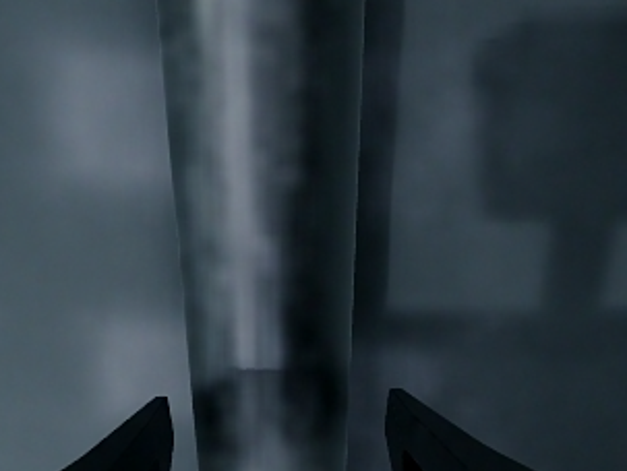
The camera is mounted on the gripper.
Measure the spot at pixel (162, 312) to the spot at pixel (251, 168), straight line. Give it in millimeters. 68
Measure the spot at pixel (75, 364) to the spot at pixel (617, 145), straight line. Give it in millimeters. 160
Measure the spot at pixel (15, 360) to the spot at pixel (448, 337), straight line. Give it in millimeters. 133
